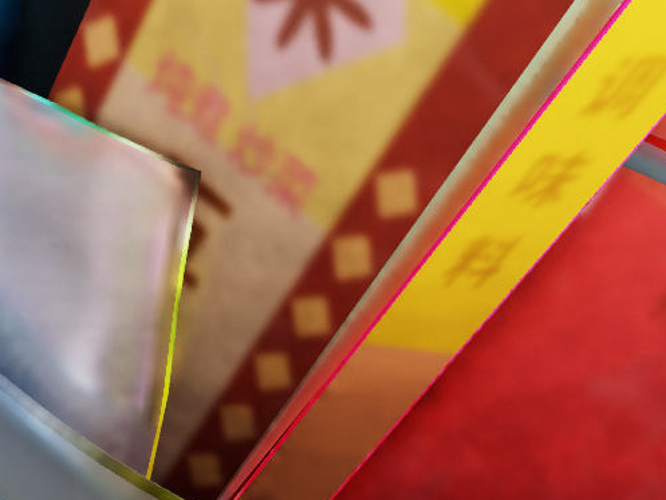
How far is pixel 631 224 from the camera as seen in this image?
6.62 inches

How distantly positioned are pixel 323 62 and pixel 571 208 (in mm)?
33

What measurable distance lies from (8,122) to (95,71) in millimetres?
15

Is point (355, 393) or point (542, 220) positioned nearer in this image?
point (542, 220)

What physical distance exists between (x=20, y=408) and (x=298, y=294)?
0.036 metres

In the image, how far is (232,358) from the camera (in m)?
0.176

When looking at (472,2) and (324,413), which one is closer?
(472,2)

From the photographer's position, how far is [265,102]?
0.529ft

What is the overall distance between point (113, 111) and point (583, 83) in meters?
0.066

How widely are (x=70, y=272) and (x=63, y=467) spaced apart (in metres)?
0.027

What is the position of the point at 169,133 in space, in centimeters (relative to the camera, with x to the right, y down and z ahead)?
(-2.1, -1.5, 17.2)

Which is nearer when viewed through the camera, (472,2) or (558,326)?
(472,2)

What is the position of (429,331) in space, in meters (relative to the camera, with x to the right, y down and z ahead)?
(0.012, 0.010, 0.165)

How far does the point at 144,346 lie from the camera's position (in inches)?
7.19

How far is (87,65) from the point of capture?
17.7 centimetres

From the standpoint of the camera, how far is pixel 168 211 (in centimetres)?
17.1

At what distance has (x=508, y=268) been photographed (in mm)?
157

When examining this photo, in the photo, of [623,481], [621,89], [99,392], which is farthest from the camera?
[99,392]

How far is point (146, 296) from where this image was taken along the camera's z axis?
17.8cm

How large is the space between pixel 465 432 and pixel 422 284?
26 millimetres

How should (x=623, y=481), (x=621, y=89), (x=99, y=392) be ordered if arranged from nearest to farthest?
(x=621, y=89)
(x=623, y=481)
(x=99, y=392)

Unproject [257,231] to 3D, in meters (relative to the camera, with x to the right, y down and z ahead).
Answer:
(-0.009, -0.002, 0.168)

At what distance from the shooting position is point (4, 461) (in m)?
0.186
